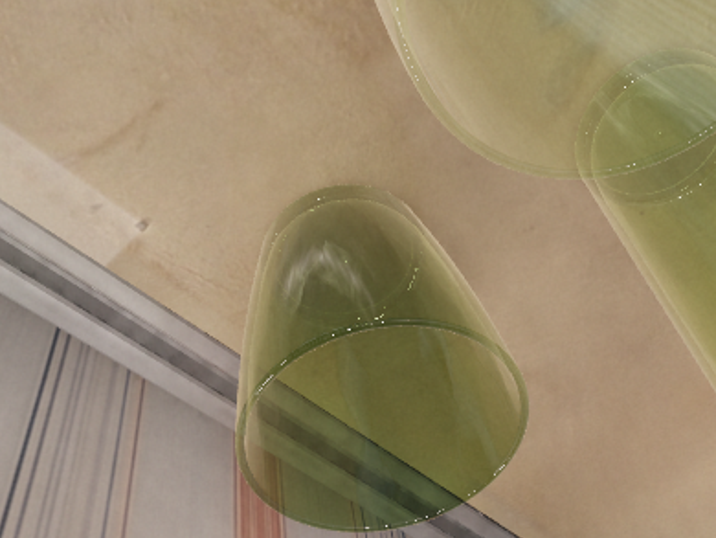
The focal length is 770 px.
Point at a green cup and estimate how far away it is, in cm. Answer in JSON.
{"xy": [375, 298], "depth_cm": 19.8}
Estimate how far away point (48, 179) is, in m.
0.253
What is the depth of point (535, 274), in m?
0.306
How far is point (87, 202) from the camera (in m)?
0.260
